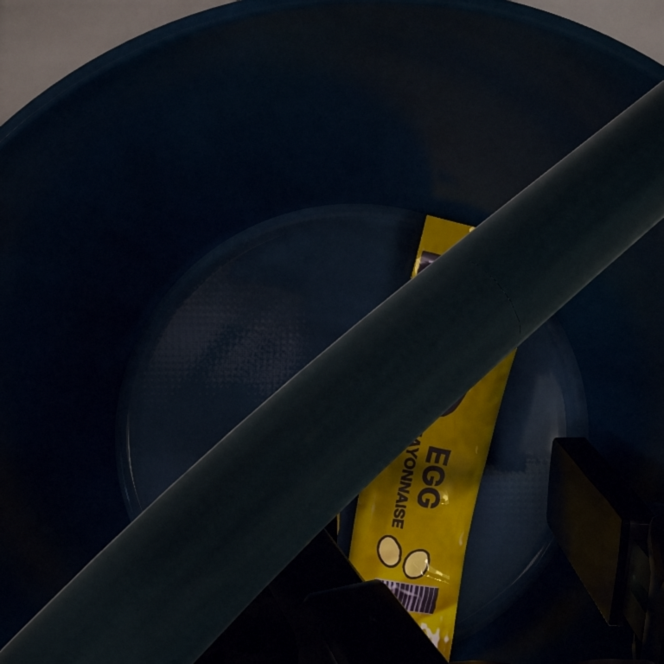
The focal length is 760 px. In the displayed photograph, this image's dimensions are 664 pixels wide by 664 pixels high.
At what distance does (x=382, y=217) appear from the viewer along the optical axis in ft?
0.59

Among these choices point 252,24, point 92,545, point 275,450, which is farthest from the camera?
point 92,545

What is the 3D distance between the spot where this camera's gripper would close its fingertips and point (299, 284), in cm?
5.5

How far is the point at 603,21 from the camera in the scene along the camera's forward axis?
0.18 meters

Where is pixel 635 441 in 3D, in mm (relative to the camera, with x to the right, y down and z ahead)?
(69, 25, 173)

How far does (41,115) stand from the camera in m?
0.12

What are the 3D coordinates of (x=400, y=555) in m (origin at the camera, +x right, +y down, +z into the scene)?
(0.016, 0.053, 0.181)

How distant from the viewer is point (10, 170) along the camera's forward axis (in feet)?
0.39

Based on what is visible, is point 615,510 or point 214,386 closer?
point 615,510

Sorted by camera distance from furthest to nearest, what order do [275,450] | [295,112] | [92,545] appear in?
1. [92,545]
2. [295,112]
3. [275,450]

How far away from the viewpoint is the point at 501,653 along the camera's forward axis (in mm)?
183

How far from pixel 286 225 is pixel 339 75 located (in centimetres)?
5.4

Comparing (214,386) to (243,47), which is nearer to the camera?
(243,47)

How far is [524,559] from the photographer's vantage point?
19.2 centimetres

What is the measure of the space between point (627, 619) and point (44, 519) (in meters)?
0.12

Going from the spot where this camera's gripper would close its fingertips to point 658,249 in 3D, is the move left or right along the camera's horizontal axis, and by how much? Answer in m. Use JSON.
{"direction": "right", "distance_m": 0.039}

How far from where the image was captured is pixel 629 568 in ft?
0.43

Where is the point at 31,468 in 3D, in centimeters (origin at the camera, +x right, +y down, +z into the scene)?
(-6.3, 2.8, 15.7)

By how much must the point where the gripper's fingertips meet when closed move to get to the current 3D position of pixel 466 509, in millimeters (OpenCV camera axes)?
(8, 10, 11)

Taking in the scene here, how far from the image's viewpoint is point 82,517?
171mm

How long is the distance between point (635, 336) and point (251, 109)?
0.311ft

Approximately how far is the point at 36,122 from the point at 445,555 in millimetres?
130

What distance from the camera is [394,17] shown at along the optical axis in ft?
0.39

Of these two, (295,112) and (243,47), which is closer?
(243,47)

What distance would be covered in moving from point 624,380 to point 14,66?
0.524 ft

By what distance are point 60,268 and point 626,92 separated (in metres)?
0.11
